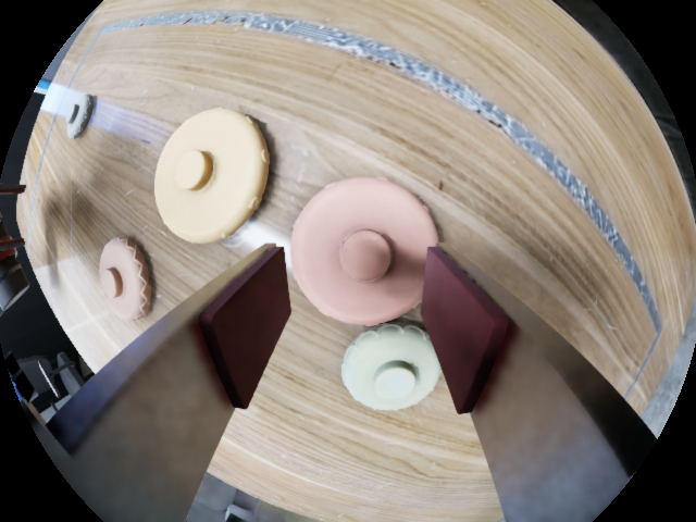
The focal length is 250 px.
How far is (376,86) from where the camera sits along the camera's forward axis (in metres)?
0.13

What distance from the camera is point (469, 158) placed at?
0.447 feet

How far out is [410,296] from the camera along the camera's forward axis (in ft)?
0.43

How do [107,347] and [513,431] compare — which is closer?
[513,431]

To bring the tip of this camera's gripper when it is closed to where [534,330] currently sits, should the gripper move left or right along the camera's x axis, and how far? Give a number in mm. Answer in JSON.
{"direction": "right", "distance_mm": 24}

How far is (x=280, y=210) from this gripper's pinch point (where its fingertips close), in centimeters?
9.3

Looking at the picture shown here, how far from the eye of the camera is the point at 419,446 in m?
0.17

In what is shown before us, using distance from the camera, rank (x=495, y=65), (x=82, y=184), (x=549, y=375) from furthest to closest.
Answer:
(x=82, y=184) > (x=495, y=65) > (x=549, y=375)

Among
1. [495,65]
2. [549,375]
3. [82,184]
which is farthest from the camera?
[82,184]

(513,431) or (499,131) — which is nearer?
(513,431)

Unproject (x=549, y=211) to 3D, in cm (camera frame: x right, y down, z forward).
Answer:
(14.9, -3.6, 13.6)

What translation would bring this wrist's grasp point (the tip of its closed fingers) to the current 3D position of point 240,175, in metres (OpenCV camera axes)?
(-0.065, -0.056, 0.053)

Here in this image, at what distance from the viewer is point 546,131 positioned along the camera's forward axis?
127 millimetres

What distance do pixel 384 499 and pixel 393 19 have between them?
0.46m

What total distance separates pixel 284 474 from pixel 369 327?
0.658 feet

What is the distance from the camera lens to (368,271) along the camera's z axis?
12.2 cm

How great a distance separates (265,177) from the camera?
137mm

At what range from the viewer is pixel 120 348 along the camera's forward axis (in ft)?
0.58

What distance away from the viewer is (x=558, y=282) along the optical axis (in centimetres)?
14.3

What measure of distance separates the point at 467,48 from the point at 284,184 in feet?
0.57

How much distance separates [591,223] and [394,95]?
7.53 inches

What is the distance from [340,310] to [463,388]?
0.10 metres

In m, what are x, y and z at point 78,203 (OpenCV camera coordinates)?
(-0.316, -0.067, 0.158)

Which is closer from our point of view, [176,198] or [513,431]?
[513,431]

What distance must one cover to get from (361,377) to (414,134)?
0.16 meters

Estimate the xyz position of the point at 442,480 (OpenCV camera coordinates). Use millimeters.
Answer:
(101, 235, 176)

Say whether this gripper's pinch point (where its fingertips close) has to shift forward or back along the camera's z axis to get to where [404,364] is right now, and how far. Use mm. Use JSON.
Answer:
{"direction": "forward", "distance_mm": 58}
